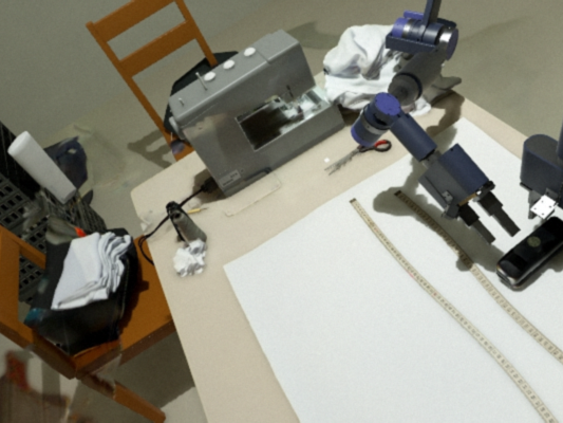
In the comparison between the white fabric scraps near (186, 255) and the wooden chair near (142, 57), the closer to the camera is the white fabric scraps.
Between the wooden chair near (142, 57) and the grey sewing machine near (254, 81), the distance is 1.21m.
Of the grey sewing machine near (254, 81) and the cream measuring tape near (481, 277), the one with the larger depth is the grey sewing machine.
Along the camera's viewing axis, pixel (260, 123) is 1.35m out.
Measured point to point, the white fabric scraps near (186, 255) and the cream measuring tape near (481, 277) are 0.68m apart.
Along the camera's viewing axis, pixel (320, 294) is 1.04m out.
The 3D distance between pixel (102, 304) and pixel (260, 123) comes to 0.77m.
